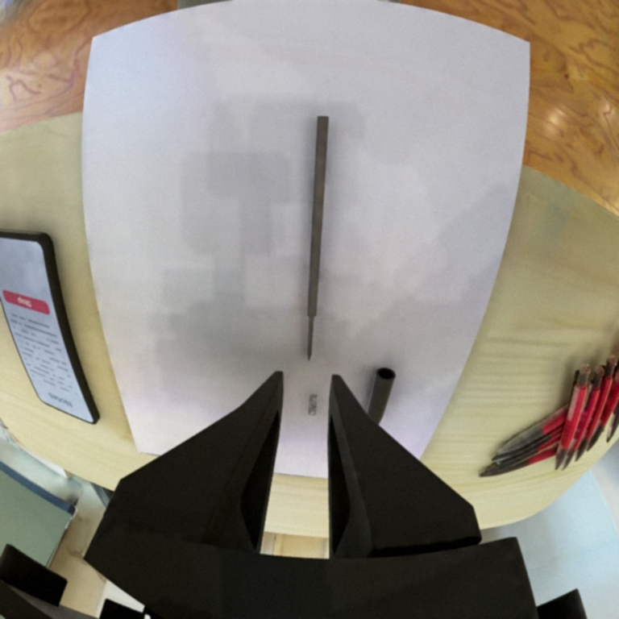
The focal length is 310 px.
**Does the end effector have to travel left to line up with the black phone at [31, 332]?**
yes

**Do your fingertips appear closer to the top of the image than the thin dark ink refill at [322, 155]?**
no

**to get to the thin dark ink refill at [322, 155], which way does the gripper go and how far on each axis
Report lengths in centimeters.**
right by 0.4cm, up by 8.0cm and forward by 3.2cm

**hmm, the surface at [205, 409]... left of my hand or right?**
left

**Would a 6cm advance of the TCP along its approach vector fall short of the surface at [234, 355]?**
no

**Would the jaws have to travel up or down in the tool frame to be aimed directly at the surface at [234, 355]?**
down

